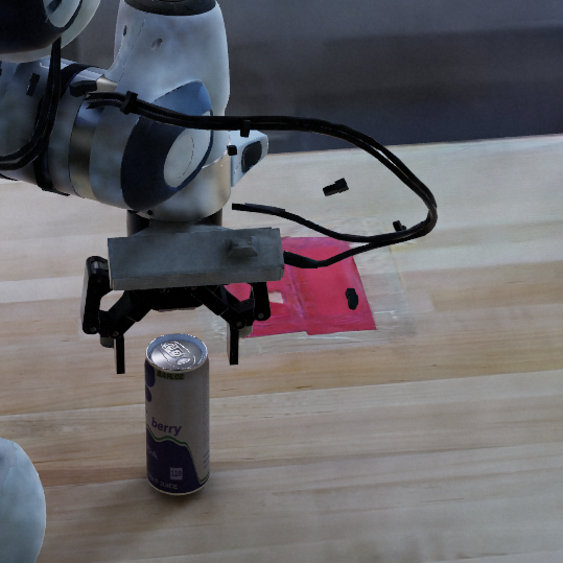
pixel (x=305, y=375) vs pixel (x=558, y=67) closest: pixel (x=305, y=375)
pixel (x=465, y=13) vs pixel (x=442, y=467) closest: pixel (x=442, y=467)
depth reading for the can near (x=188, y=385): 2.05 m
